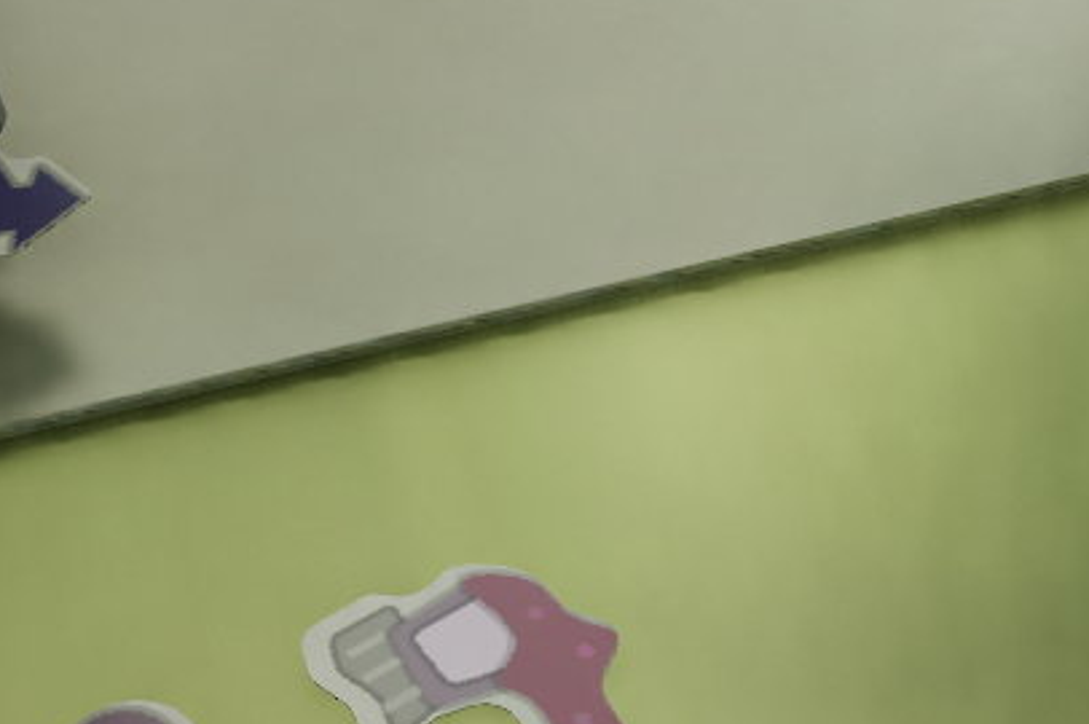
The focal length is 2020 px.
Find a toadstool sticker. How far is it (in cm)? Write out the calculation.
Pixel: (355, 652)
Endpoints: (303, 647), (603, 676)
Size in the image = √((603 - 303)² + (676 - 647)²) = 301 px
True size ≈ 3.0 cm
Distance = focal length × true size / size in the image = 2020 × 3.0 / 301 = 20.1 cm
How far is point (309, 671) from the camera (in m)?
0.20
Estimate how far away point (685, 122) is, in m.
0.26
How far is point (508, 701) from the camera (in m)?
0.20
